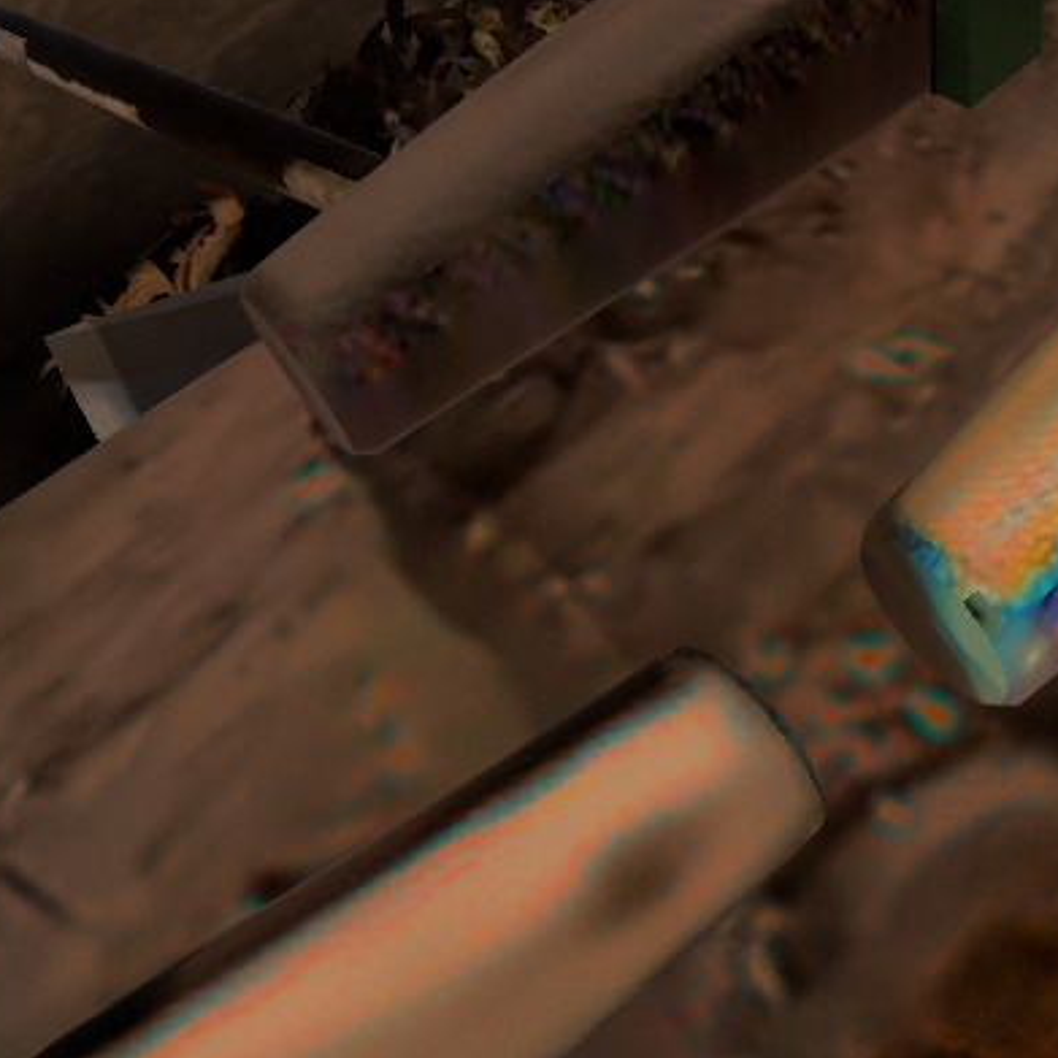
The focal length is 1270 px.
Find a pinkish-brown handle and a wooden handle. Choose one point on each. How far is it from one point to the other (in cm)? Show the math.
Pinkish-brown handle: at (734, 93), depth ≈ 19.3 cm
Wooden handle: at (480, 918), depth ≈ 14.4 cm
Difference across the image ≈ 11.5 cm
Depth difference = 19.3 - 14.4 = 4.9 cm
Straight-line distance = √(difference across the image² + depth difference²) = √(11.5² + 4.9²) = 12.5 cm
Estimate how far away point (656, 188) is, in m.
0.191
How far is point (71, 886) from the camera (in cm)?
19.2
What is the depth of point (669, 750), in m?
0.158
